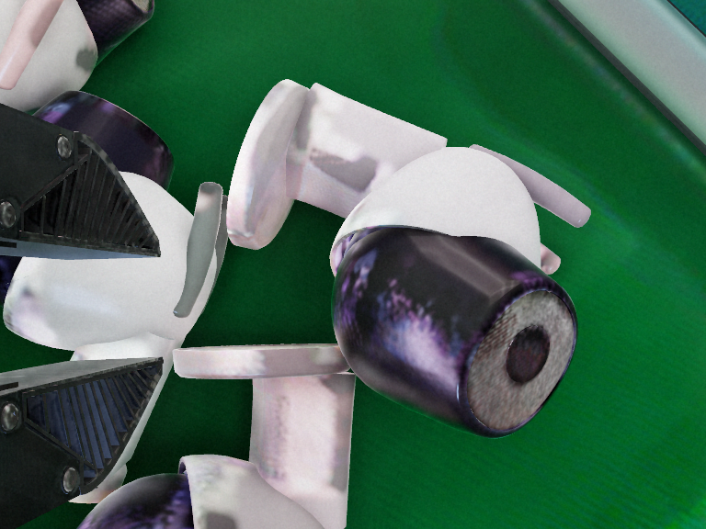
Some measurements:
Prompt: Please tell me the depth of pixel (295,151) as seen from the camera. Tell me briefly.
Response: 316mm, roughly.

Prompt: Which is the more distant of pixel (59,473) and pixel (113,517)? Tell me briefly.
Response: It's pixel (113,517).

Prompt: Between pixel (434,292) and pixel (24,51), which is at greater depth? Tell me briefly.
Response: Pixel (24,51) is deeper.

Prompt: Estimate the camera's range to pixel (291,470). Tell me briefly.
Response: 300mm from the camera.

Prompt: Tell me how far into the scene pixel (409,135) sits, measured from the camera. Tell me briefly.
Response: It's 315mm away.

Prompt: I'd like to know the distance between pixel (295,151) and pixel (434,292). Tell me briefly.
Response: Somewhere around 100mm.

